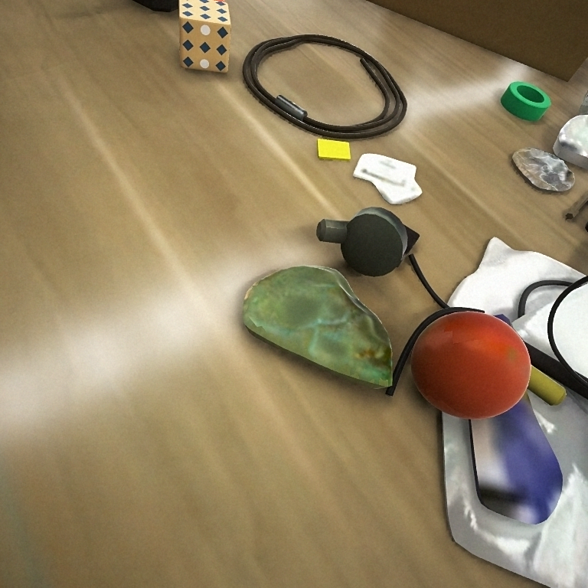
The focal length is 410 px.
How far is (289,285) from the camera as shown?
30.6 centimetres

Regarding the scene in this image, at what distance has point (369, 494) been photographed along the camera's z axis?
261 millimetres

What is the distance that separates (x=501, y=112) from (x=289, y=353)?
0.521m

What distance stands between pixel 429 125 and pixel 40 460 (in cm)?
53.9

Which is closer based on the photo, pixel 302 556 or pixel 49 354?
pixel 302 556

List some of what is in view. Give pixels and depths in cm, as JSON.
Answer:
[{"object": "black cable coil", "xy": [289, 115], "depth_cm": 46.4}, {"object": "green tape roll", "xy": [527, 95], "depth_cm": 61.2}, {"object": "cube", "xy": [197, 33], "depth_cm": 45.2}, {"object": "green mottled slab", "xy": [292, 309], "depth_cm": 30.1}, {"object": "yellow cylindrical rod", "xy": [543, 389], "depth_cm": 31.3}, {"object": "red orange ball", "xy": [460, 378], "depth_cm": 25.3}]

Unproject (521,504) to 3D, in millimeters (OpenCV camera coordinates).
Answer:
(148, 137, 265)

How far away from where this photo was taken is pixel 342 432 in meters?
0.280

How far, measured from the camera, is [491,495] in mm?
264

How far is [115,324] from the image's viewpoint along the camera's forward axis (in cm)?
28.9

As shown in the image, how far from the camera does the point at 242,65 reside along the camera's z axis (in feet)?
1.686

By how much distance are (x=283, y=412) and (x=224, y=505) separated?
6.8 cm

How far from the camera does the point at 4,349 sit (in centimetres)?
26.4

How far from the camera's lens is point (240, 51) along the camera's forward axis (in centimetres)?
53.1

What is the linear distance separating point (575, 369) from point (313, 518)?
24.5 cm

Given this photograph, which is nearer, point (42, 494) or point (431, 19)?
point (42, 494)

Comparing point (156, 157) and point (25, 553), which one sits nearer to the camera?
point (25, 553)

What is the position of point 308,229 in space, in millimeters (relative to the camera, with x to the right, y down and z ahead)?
(14, -61, 380)
